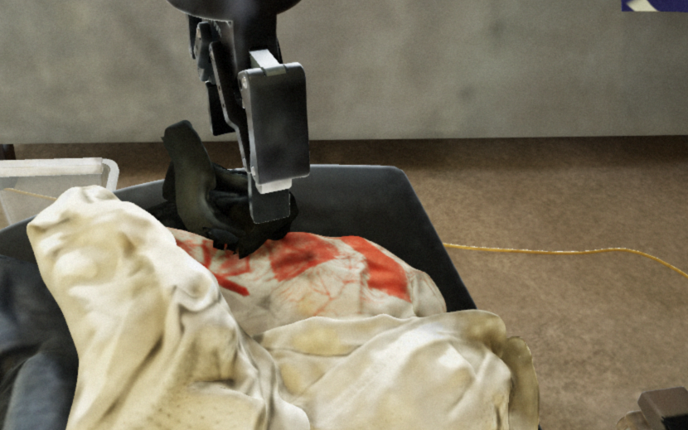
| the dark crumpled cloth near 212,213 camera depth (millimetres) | 401 |
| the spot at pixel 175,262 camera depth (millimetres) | 341 |
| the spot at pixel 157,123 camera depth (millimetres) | 1255 |
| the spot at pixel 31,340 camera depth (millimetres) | 365 |
